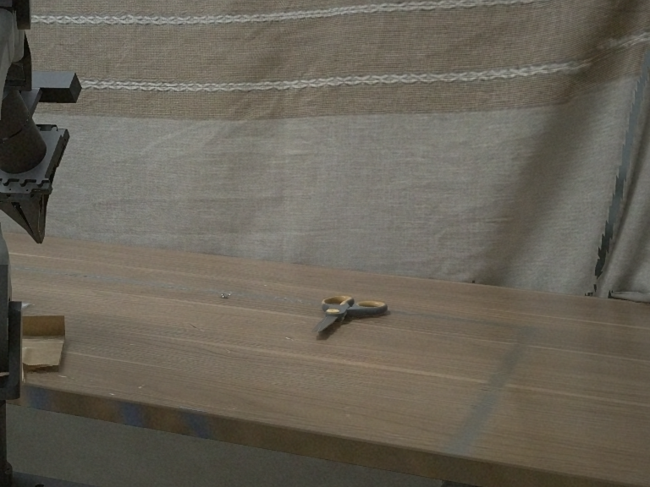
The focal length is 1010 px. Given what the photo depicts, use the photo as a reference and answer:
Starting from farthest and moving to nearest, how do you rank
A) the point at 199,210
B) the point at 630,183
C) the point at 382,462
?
the point at 199,210 → the point at 630,183 → the point at 382,462

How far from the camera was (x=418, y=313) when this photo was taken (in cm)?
133.7

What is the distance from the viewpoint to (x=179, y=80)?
5.495 ft

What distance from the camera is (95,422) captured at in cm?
182.3

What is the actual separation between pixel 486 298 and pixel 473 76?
34.0 centimetres

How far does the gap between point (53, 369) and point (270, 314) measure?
34.5 cm

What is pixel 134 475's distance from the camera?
180.7 centimetres

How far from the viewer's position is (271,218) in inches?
65.62

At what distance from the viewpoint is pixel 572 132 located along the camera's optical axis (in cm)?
148.9

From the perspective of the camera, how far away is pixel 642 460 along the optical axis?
83.7cm

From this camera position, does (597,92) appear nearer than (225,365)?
No

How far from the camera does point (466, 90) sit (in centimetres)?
152.6

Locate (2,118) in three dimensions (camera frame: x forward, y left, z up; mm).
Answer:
(1039, 333, 129)

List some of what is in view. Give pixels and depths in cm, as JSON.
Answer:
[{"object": "scissors", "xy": [352, 309], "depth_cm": 128.5}]

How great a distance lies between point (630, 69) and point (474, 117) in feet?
0.770

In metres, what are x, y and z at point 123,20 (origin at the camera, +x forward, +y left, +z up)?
(1.692, 0.339, 0.374)

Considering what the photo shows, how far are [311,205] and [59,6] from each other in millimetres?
558

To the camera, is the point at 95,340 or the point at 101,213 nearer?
the point at 95,340
